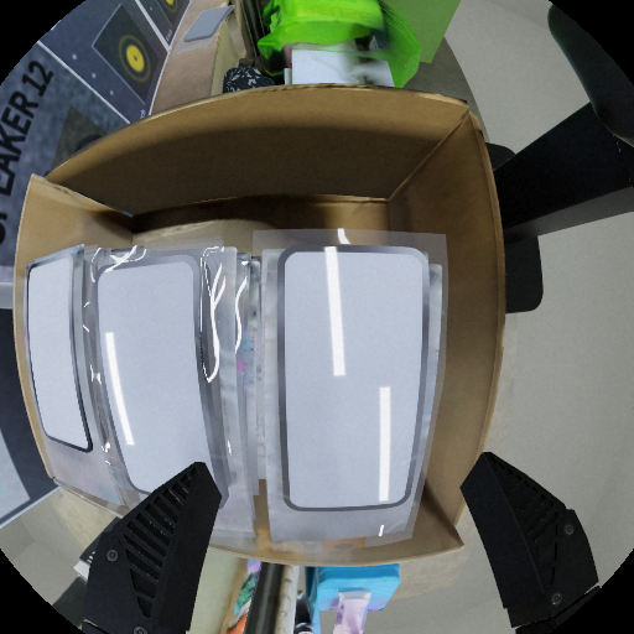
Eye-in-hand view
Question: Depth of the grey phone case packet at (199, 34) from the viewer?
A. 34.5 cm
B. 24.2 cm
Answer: A

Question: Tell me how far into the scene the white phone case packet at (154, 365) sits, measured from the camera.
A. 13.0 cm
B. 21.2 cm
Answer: A

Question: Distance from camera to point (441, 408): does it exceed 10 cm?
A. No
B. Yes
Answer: B

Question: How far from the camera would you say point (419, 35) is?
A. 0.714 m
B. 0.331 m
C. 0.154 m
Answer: A

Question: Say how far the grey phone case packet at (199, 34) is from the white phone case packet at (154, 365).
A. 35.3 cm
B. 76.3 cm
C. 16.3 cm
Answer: B

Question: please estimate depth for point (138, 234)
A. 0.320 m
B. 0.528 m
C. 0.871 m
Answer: A

